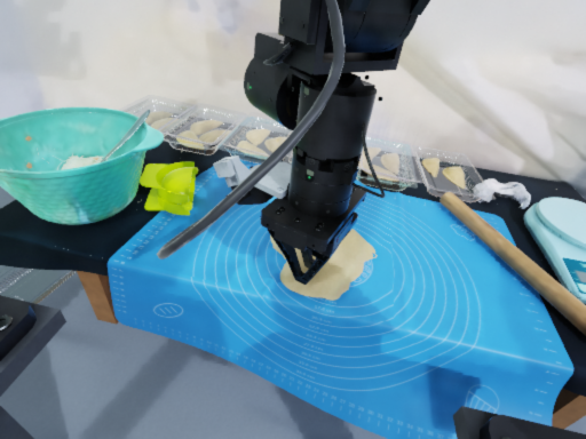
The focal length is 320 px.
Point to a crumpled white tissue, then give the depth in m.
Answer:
(513, 189), 0.583 m

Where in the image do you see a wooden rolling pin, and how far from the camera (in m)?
[484,230], 0.470 m

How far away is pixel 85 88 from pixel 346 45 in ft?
2.605

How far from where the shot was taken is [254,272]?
0.384 m

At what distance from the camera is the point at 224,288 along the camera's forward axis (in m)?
0.363

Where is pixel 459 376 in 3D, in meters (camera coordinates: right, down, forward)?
(0.181, 0.171, 0.350)

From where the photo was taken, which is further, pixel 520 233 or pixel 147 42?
pixel 147 42

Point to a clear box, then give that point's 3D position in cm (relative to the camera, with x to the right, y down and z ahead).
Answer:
(216, 119), at (-16.4, -21.6, 69.5)

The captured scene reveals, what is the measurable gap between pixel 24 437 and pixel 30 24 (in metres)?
0.810

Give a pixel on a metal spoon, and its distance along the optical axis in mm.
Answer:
[143,119], 440 mm

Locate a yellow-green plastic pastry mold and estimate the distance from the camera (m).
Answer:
(168, 193), 0.432 m

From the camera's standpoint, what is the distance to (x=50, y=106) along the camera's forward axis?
0.809 m

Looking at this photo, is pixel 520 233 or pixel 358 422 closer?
pixel 358 422

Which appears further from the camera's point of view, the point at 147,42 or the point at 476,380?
the point at 147,42

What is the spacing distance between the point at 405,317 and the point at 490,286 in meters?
0.139

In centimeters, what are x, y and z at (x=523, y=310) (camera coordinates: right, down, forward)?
(27.4, 10.8, 38.2)

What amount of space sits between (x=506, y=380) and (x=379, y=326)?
147mm

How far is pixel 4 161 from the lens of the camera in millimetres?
398

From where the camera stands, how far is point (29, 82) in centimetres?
78.3

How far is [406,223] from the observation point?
0.498m

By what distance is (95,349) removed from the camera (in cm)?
51.5

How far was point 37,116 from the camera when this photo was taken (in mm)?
437
